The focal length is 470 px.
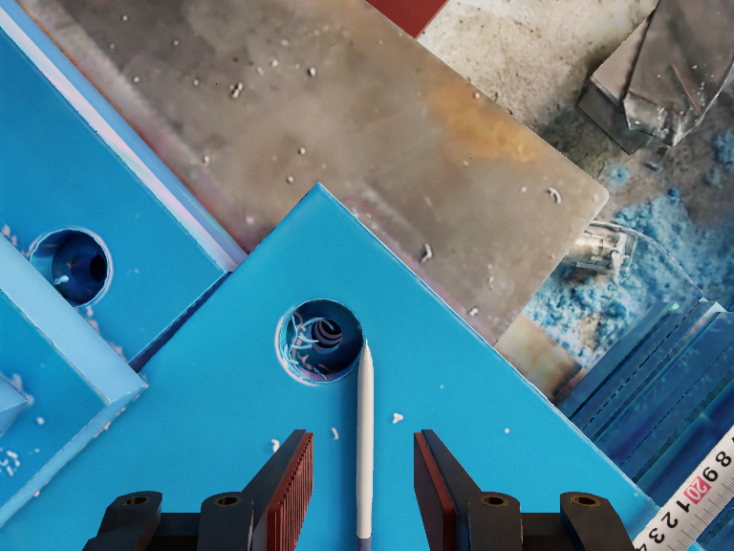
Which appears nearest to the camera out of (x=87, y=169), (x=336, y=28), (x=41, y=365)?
(x=41, y=365)

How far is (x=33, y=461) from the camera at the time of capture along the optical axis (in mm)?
194

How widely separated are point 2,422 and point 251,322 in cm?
10.5

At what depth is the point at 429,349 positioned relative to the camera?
0.744 feet

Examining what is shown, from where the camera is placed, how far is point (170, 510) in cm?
22.8

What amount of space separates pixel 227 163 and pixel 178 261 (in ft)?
0.393

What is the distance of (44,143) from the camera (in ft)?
0.738

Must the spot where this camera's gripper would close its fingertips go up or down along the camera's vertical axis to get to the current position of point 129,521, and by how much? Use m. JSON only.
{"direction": "up", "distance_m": 0.022}

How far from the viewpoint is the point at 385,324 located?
0.744ft

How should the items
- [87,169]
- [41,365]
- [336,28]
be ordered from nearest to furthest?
[41,365], [87,169], [336,28]

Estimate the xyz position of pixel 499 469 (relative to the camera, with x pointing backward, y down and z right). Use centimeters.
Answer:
(-22.7, 9.4, 6.5)

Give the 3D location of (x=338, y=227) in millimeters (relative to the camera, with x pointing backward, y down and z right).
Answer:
(-226, -23, -14)

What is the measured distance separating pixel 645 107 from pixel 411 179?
82.0 cm

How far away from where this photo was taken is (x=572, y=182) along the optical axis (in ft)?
1.054

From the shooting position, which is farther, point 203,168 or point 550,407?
point 203,168

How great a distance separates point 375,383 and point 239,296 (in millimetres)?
78

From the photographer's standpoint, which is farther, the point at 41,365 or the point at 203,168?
the point at 203,168

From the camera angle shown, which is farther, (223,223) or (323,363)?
(223,223)

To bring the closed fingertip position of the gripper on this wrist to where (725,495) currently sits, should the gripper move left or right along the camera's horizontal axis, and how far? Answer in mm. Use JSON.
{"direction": "right", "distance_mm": 173}

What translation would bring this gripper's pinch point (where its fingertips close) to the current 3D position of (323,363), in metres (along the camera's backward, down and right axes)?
(-0.066, -0.025, -0.021)

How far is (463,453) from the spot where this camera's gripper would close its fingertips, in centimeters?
7.2

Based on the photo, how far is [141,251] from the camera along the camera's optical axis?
225mm

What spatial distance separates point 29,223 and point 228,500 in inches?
7.72

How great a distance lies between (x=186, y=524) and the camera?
9.9 cm

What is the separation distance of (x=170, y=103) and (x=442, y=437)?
27.8 cm

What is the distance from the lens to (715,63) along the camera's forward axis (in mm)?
908

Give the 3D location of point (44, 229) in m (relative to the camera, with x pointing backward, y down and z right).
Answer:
(-0.225, -0.022, -0.156)
